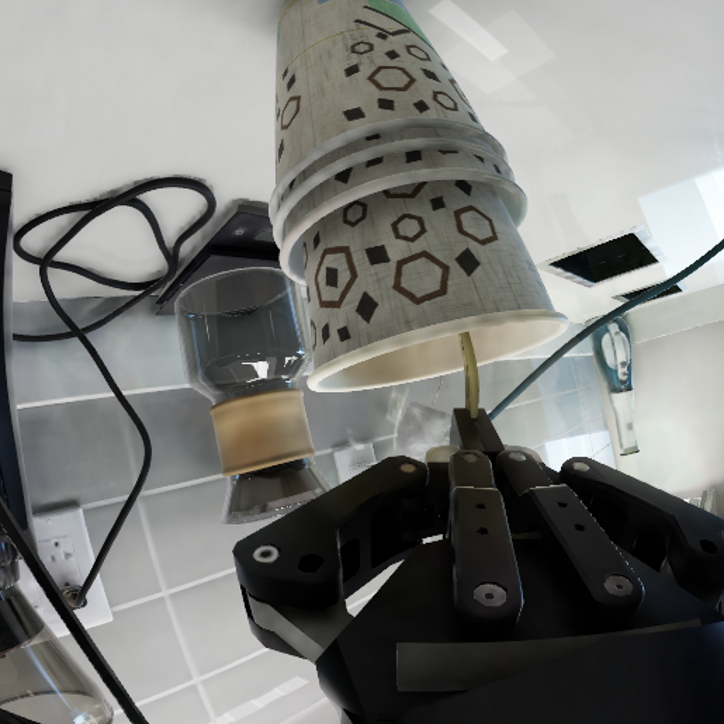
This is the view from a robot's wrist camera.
Operator: So how far away from us is the glass coffee carafe located at column 239, row 349 in this picture?
Robot: Roughly 370 mm.
Operator: Which of the two, the spot at pixel column 419, row 557 or the paper cup located at column 326, row 193, is further from the camera?
Robot: I think the paper cup located at column 326, row 193.
Operator: Would you say the spot at pixel column 577, row 609 is behind the black power cord located at column 94, row 208, depth-wise, from the camera's view? Reply YES or NO.
Robot: NO.
